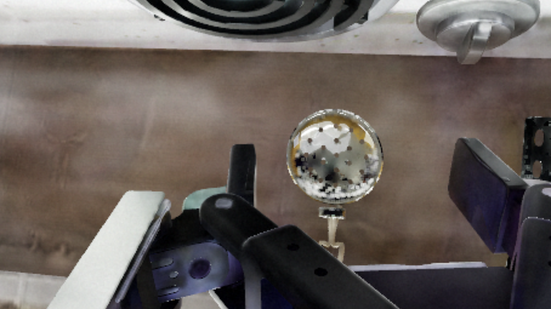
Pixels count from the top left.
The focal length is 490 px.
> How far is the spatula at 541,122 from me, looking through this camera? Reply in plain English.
Somewhere near 21.0 cm.
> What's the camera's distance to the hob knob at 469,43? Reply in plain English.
Approximately 22.8 cm.
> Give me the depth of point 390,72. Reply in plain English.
About 29.2 cm from the camera.
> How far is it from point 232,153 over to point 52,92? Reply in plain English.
Somewhere around 21.8 cm.
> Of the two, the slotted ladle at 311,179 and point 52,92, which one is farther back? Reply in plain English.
Point 52,92, I'd say.
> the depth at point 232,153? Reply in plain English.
Approximately 15.2 cm.
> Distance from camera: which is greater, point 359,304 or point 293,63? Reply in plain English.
The more distant is point 293,63.
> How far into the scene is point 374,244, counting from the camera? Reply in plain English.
Estimated at 27.3 cm.
